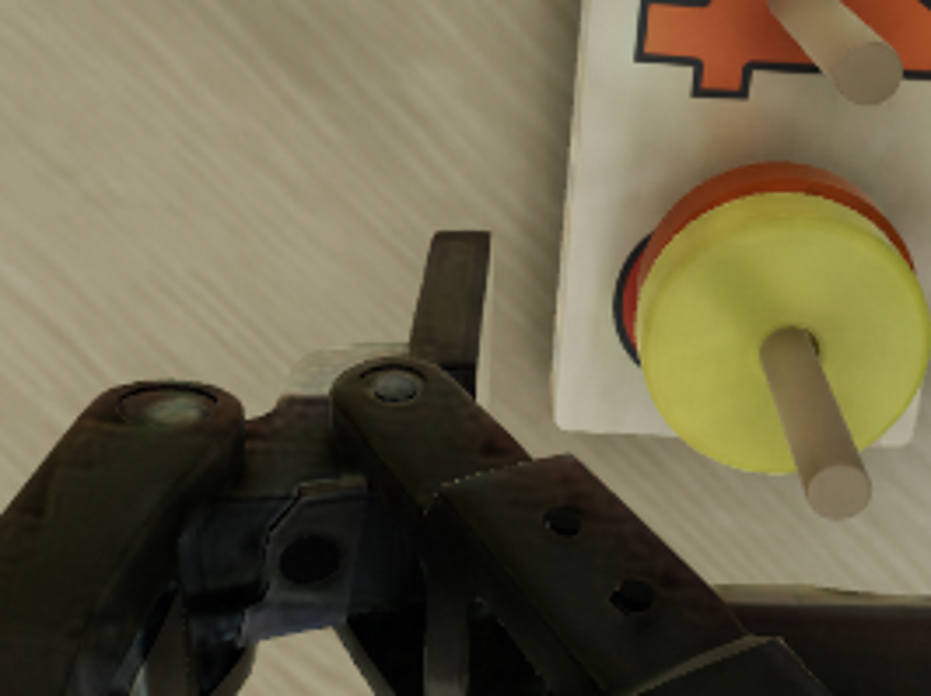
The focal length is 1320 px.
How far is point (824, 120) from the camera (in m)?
0.179
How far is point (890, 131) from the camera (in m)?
0.179
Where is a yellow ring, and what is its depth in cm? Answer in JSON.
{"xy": [876, 320], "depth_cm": 16.5}
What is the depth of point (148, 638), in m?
0.095
